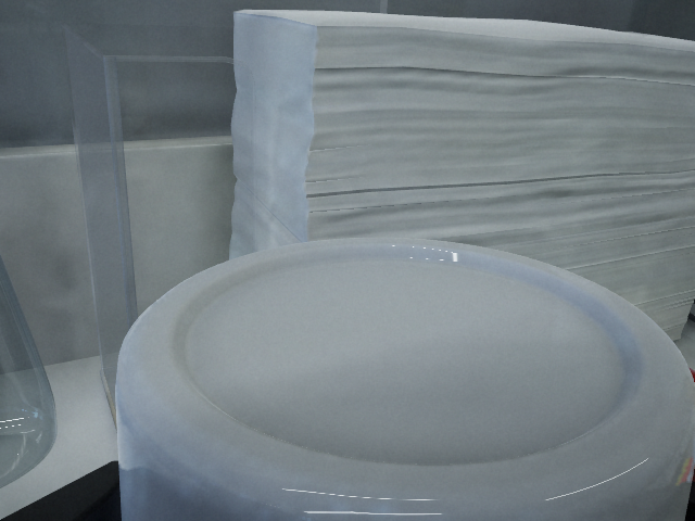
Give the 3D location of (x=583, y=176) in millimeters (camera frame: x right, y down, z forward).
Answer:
(101, -36, 282)

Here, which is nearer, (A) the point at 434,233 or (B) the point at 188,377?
(B) the point at 188,377

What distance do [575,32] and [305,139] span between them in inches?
4.84

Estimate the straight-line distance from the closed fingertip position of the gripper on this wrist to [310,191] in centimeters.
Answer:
13.4

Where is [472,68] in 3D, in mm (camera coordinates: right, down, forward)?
(44, -68, 234)

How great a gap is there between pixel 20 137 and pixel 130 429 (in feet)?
0.85

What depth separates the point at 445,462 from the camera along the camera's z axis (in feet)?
0.20

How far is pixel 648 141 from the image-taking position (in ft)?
0.96

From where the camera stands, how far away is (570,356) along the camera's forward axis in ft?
0.27

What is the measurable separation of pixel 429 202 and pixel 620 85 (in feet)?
0.32

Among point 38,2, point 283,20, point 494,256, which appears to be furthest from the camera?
point 38,2

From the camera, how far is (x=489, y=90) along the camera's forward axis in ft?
0.79

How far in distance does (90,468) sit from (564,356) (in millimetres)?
221

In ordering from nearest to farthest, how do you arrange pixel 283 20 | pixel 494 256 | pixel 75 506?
pixel 75 506, pixel 494 256, pixel 283 20

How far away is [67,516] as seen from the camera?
0.260ft

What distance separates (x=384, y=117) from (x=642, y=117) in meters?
0.13

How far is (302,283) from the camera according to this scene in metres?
0.10

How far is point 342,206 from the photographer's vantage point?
231 millimetres

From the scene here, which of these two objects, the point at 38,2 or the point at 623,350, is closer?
the point at 623,350

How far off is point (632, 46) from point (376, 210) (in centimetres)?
12.6

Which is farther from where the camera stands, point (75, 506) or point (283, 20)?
point (283, 20)

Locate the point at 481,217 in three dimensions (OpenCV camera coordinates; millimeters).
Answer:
(53, -17, 262)

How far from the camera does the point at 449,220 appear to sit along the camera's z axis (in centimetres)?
25.4

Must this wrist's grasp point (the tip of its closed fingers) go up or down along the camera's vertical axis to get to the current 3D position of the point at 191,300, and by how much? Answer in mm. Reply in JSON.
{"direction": "up", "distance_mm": 32}

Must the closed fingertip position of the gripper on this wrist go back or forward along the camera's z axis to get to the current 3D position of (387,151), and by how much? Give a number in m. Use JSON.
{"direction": "forward", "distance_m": 0.126}

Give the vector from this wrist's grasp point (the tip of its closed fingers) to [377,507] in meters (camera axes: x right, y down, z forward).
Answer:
(-0.002, -0.017, -0.050)

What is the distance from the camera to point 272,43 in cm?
23.3
